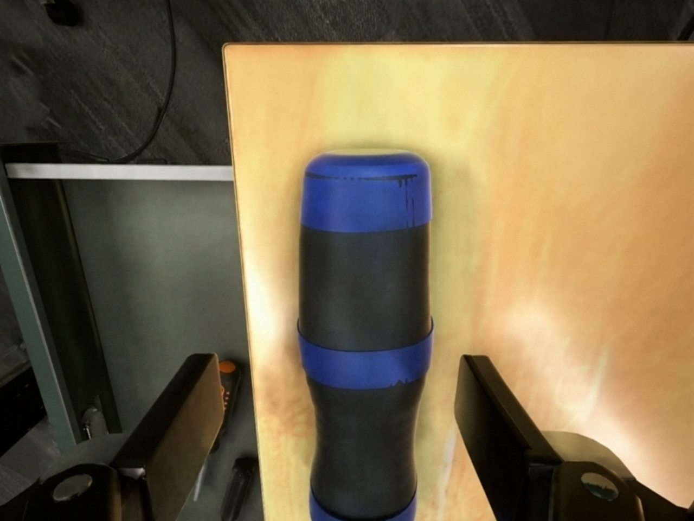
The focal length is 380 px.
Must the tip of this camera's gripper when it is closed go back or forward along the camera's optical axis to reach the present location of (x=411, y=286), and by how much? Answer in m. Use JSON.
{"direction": "back", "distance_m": 0.021}

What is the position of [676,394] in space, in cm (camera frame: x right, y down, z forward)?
(11.3, 4.6, 13.0)

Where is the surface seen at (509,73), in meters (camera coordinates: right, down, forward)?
(0.043, -0.049, 0.100)

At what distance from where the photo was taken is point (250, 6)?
0.860 metres

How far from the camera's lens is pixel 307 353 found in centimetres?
9.7

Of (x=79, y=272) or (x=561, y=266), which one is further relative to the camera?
(x=79, y=272)

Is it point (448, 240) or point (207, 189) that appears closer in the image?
point (448, 240)

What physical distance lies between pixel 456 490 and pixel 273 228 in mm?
123

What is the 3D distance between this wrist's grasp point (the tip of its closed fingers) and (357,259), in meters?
0.040

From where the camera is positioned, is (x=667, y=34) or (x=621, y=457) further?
(x=667, y=34)

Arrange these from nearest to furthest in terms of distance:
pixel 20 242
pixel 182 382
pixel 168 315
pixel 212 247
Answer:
pixel 182 382 → pixel 20 242 → pixel 212 247 → pixel 168 315

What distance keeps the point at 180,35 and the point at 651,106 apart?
1033mm

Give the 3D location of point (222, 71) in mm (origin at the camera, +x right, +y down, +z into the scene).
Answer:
(-298, -451, 905)

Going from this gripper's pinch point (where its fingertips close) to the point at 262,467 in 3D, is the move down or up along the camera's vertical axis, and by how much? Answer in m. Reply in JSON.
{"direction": "down", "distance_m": 0.050}

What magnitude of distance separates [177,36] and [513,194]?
1.025 metres

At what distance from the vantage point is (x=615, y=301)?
0.120 m

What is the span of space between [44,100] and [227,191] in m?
0.960

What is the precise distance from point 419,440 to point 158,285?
298mm

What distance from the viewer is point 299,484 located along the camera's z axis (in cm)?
15.0

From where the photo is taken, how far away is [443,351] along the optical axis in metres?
0.128

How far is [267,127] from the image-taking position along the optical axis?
0.352 ft

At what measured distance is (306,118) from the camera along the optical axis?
0.106 m

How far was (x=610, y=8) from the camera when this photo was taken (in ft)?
2.740

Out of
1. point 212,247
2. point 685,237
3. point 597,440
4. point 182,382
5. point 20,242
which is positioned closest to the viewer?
point 182,382

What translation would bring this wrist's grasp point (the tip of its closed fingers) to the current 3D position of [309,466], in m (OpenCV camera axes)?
(-0.012, 0.049, 0.037)

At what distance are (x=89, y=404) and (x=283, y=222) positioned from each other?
382 mm

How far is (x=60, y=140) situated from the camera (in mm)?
971
